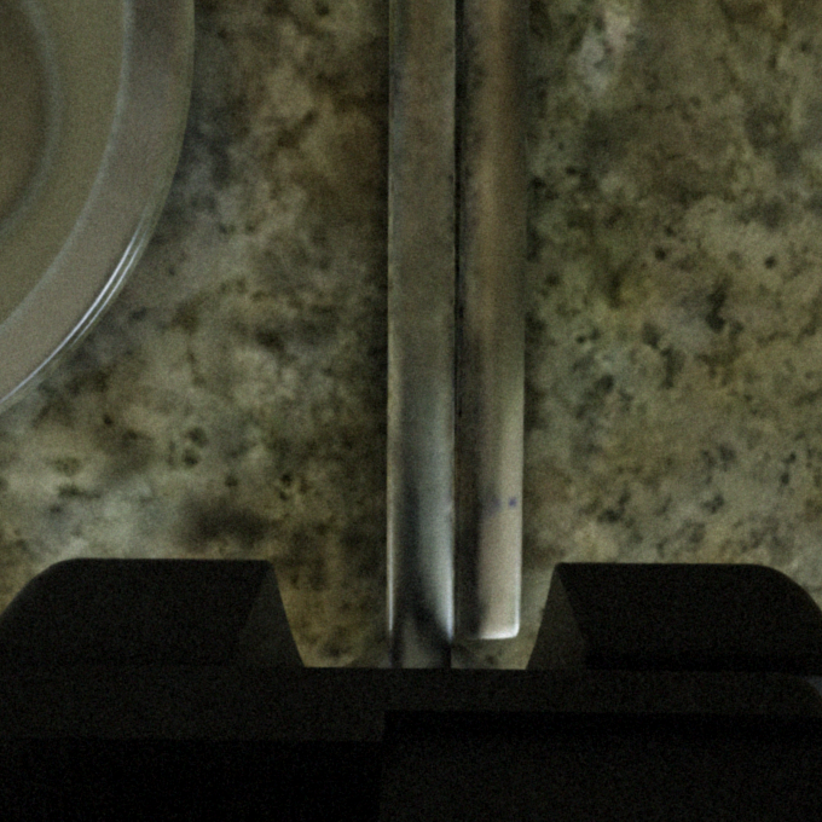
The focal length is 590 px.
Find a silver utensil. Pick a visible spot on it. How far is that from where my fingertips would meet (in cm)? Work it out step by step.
Where the fingertips would meet: pixel (417, 657), depth ≈ 15.3 cm
Silver utensil: pixel (427, 178), depth ≈ 12.5 cm
Forward = object depth − fingertip depth = 12.5 − 15.3 = -2.8 cm
Right of the fingertips ≈ 0.2 cm
Down from the fingertips ≈ -11.2 cm
Straight-line distance = √(forward² + right² + down²) = √((-2.8)² + 0.2² + (-11.2)²) = 11.5 cm
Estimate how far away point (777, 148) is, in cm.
15.1
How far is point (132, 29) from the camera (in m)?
0.078
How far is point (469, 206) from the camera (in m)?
0.130
